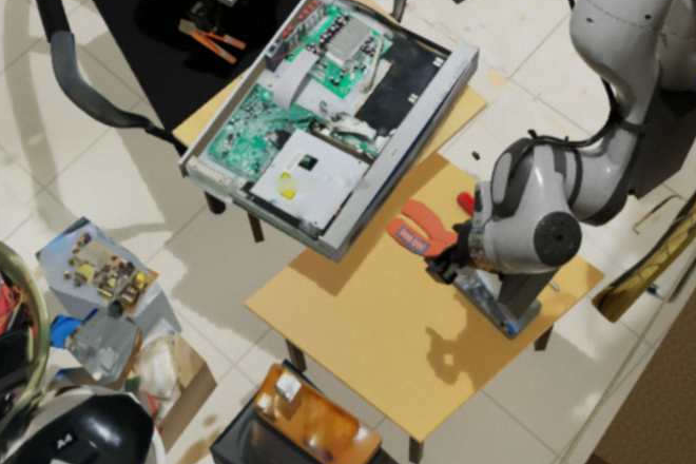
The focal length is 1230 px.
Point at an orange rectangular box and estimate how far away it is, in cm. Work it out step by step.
Pixel: (356, 443)
Endpoints: (260, 386), (369, 461)
Apparent size = √((369 - 260)² + (461 - 386)²) = 132 px
True size ≈ 21.2 cm
Depth = focal length × true size / apparent size = 1230 × 21.2 / 132 = 197.5 cm
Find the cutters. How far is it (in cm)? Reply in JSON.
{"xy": [220, 52], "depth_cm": 234.7}
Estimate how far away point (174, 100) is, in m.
2.322
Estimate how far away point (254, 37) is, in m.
2.372
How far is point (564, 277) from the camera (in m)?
2.094
